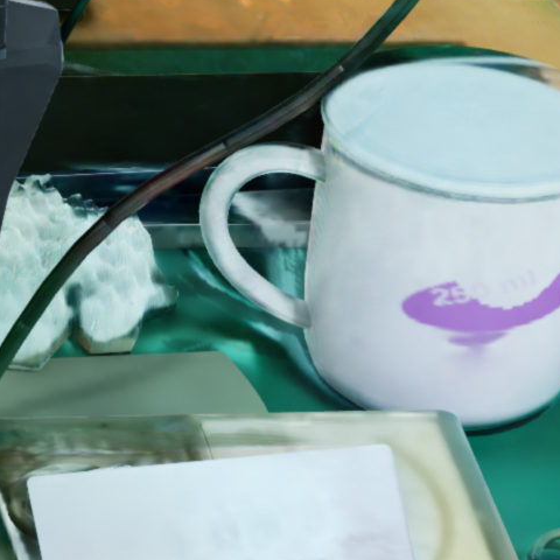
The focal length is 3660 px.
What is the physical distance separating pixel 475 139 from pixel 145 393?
0.407 ft

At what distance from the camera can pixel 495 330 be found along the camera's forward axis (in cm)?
106.0

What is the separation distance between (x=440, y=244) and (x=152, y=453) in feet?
0.36

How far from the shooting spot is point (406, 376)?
3.508ft

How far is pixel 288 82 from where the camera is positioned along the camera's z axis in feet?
4.05

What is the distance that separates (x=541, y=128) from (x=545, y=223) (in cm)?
3.4

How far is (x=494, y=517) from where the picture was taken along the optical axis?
991 mm

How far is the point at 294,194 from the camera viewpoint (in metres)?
1.19

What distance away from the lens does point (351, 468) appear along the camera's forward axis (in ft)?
3.15

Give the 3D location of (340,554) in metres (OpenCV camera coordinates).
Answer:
(0.016, 0.071, 0.951)

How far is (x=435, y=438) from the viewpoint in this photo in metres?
1.02

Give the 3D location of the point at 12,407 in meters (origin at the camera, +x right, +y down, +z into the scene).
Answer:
(-0.078, 0.037, 1.067)

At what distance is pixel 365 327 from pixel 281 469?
0.392ft

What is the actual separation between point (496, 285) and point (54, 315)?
13.9cm

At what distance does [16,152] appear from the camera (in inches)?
39.76

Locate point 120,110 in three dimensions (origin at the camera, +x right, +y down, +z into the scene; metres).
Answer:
(-0.052, -0.056, 1.203)

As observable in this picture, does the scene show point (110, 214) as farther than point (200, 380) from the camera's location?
No

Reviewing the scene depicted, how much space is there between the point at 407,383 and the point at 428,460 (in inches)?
2.45

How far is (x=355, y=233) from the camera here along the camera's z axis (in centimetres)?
105.9
